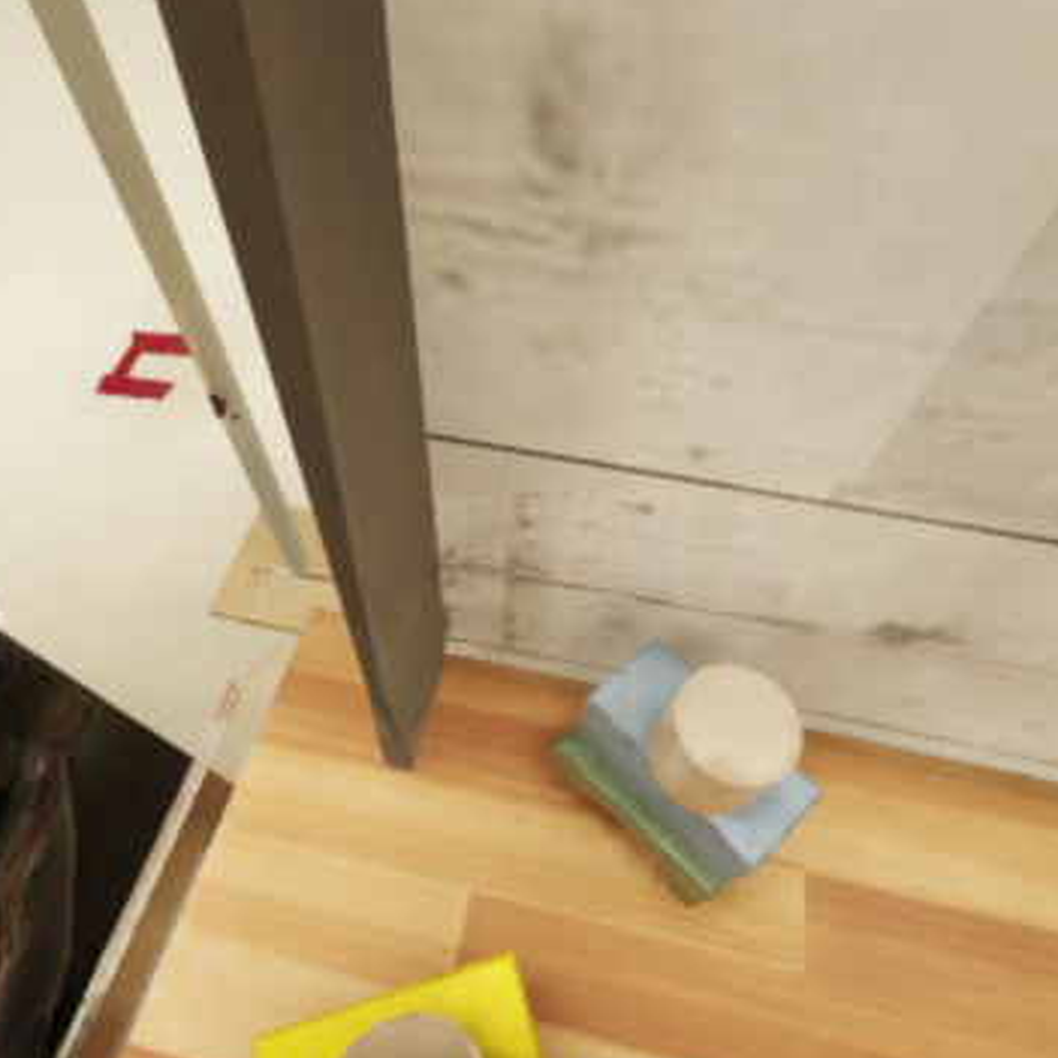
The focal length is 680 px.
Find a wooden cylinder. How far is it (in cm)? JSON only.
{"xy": [709, 715], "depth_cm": 15.5}
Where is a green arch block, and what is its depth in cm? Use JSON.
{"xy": [589, 779], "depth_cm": 20.6}
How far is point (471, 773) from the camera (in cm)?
23.5
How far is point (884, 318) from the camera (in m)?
0.108
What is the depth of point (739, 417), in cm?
13.2
